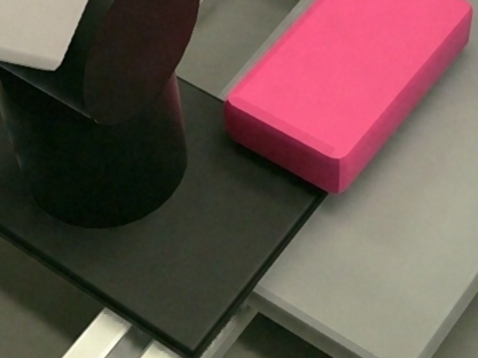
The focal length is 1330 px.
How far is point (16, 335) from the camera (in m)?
0.440
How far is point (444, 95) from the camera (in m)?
0.429
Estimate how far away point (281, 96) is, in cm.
40.8
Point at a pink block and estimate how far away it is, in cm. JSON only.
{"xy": [365, 44], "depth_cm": 41.8}
